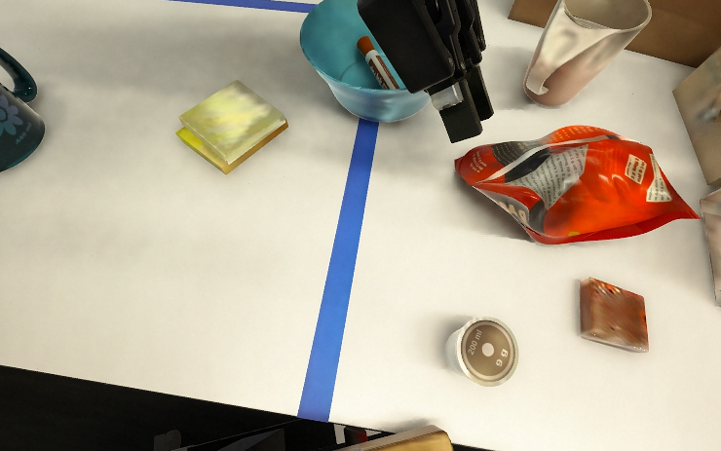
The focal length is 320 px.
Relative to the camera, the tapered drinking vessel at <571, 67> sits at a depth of 32.3 cm.
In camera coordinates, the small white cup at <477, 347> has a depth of 21.8 cm.
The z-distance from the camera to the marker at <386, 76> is 36.5 cm.
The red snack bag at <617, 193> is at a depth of 24.0 cm.
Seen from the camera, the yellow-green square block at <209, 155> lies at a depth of 33.1 cm.
